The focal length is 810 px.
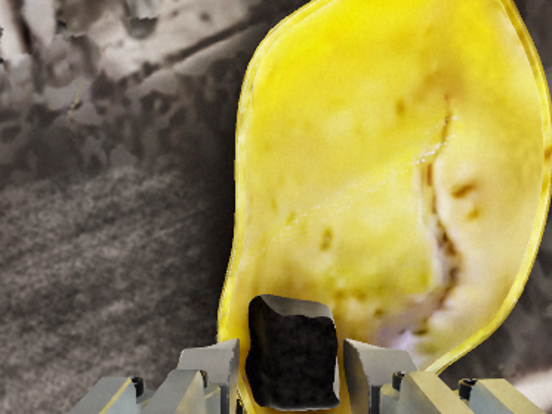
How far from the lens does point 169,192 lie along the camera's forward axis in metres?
0.246

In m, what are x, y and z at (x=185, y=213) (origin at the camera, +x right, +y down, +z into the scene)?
(-0.027, 0.002, 0.247)

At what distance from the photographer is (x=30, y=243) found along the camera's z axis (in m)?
0.248

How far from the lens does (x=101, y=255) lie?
9.77 inches

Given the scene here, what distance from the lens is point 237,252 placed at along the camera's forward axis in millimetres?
219

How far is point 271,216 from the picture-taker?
238mm

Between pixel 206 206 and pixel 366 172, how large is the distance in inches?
1.94

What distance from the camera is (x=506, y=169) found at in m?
0.233

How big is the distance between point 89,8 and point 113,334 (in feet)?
0.327

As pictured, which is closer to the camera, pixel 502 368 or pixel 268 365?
pixel 268 365

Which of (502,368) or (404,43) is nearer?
(404,43)

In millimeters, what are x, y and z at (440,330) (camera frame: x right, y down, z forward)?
(48, 36, 242)

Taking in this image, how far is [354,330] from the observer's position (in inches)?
9.76

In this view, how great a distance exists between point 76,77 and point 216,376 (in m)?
0.109

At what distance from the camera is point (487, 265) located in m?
0.237

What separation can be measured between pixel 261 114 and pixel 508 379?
0.113 m
